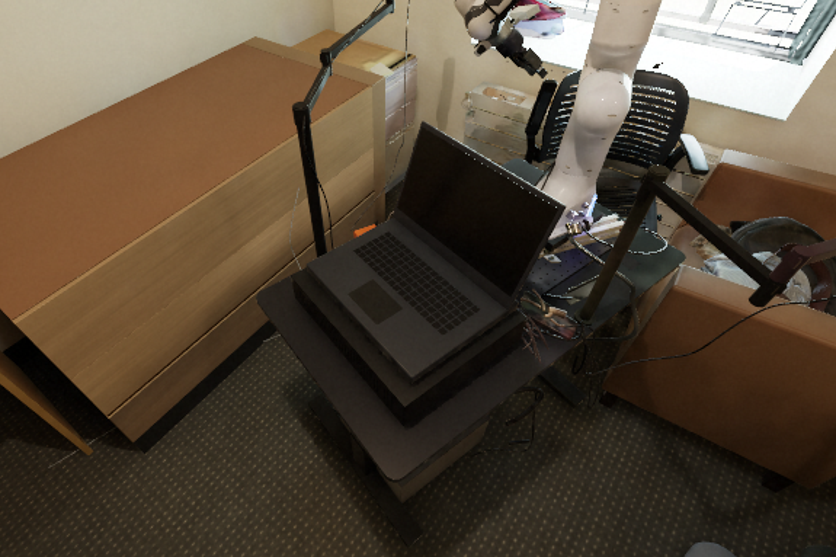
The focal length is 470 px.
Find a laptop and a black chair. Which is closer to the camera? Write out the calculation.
Laptop: pixel (465, 211), depth ≈ 103.7 cm
Black chair: pixel (653, 77), depth ≈ 165.8 cm
Compare the depths: 103.7 < 165.8
Closer to the camera: laptop
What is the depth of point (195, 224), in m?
1.424
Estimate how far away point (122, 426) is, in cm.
157.1
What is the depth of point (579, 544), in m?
1.474
